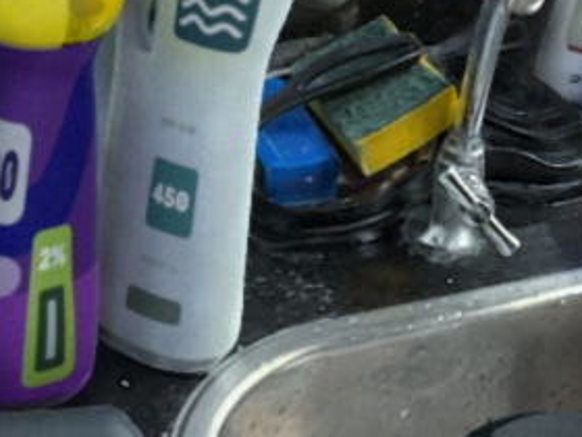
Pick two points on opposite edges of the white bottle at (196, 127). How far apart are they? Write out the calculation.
Actual size ≈ 7.1 cm
Endpoints: (108, 122), (257, 132)
Size in the image = √((257 − 108)² + (132 − 122)²) = 149 px
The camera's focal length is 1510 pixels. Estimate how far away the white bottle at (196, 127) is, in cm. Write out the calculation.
Distance from the camera = focal length × actual size ÷ size in the image = 1510 × 7.1 ÷ 149 = 72.0 cm
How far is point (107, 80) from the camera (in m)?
0.738
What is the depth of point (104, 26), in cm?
63.2
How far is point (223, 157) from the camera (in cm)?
69.2
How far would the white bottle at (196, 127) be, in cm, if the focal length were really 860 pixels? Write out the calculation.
Distance from the camera = focal length × actual size ÷ size in the image = 860 × 7.1 ÷ 149 = 41.0 cm
